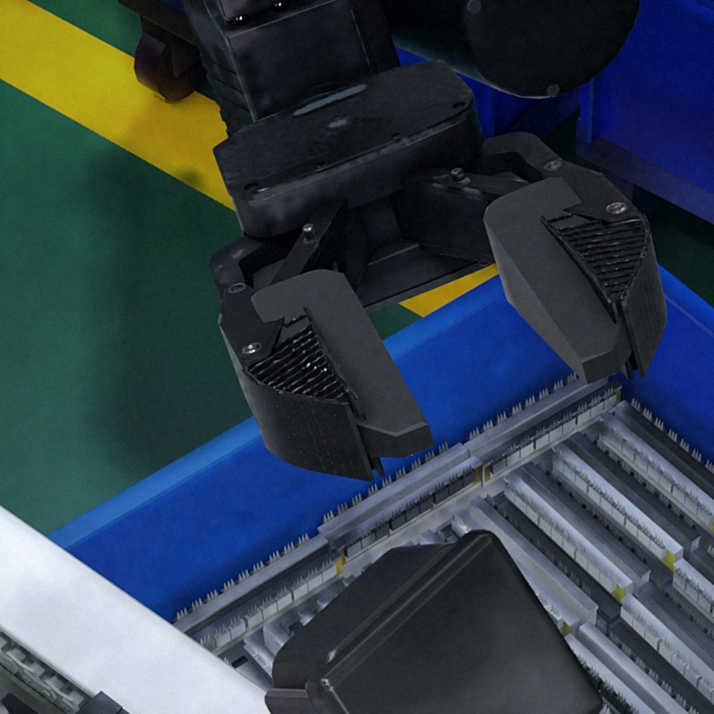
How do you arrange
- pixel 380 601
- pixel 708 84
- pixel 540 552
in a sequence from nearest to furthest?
1. pixel 380 601
2. pixel 540 552
3. pixel 708 84

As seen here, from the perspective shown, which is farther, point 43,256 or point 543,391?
point 43,256

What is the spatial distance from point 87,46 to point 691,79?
67.7 centimetres

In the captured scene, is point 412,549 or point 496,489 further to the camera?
point 496,489

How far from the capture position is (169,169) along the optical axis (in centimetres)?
209.4

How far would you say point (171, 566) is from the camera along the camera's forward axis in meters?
1.392

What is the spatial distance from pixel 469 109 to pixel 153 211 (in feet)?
4.469

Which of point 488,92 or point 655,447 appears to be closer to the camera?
point 655,447

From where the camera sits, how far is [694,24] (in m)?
1.734

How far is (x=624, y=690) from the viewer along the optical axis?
1363 mm

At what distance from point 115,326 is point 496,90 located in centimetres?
37.6

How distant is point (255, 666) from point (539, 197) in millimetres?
763

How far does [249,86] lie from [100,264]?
1271 mm

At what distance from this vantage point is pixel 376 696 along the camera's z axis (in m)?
0.430

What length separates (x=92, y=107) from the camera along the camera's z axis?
2.157 metres

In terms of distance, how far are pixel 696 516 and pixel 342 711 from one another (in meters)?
1.065

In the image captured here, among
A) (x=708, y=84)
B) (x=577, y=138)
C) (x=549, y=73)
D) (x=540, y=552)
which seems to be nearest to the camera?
(x=549, y=73)

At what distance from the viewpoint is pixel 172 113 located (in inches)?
84.51

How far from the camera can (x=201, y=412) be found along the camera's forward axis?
1894mm

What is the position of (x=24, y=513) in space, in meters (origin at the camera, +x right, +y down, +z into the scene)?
(-0.257, 0.121, 1.830)

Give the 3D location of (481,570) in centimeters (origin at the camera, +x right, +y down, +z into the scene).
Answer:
(2.3, 4.0, 44.4)

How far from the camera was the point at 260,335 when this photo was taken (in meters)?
0.656

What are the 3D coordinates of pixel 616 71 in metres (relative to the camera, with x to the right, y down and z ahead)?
(0.200, -0.220, 1.824)
